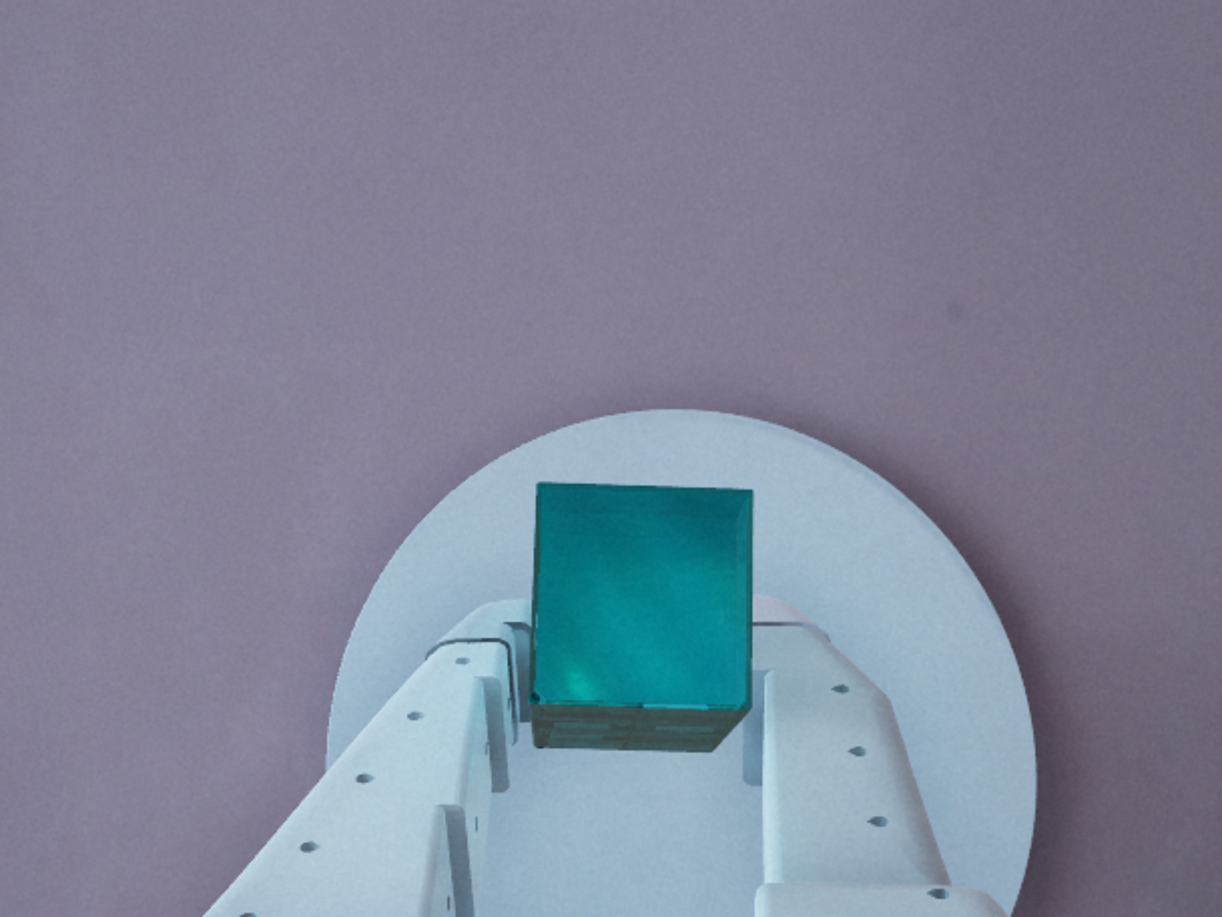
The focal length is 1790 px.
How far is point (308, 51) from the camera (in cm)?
24.5
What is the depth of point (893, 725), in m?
0.163
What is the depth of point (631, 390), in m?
0.237
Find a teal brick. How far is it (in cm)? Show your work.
Position in the image: (621, 657)
Endpoints: (532, 614), (752, 621)
Size in pixels = sqrt((752 - 532)^2 + (621 - 614)^2) = 220 px
Actual size: about 1.9 cm
Distance = focal length * actual size / size in pixels = 1790 * 1.9 / 220 = 15.5 cm
